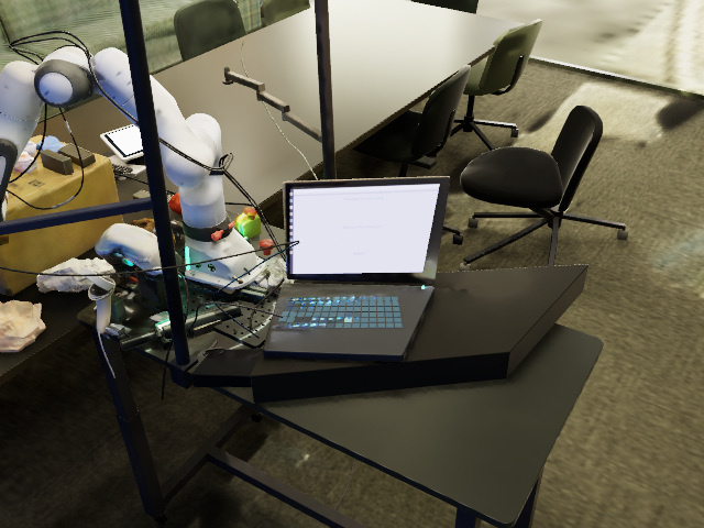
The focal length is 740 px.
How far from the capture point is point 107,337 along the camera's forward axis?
1872 millimetres

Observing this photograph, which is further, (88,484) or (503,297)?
(88,484)

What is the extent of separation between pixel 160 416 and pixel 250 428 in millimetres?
353

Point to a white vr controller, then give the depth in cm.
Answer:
(99, 296), 181.8 cm

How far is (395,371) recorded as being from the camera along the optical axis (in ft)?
5.43

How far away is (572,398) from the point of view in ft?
5.45

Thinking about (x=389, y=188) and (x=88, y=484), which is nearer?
(x=389, y=188)

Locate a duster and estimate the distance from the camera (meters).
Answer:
(54, 160), 2.280 meters

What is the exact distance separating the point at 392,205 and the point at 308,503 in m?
1.11

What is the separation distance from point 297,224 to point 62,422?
1563 millimetres

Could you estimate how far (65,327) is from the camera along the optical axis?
6.958ft

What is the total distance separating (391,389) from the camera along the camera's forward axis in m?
1.69

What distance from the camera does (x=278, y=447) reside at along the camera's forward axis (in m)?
2.70

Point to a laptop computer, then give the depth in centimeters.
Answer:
(376,211), 173.7 centimeters

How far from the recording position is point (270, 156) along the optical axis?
2.96 m

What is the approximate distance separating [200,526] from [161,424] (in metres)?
0.49

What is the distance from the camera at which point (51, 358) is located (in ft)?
10.10

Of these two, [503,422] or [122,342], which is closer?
[503,422]

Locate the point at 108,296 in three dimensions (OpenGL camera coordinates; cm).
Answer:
(-59.7, -8.0, -182.3)

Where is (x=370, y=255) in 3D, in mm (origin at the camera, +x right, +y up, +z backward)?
(44, 20, -1796)
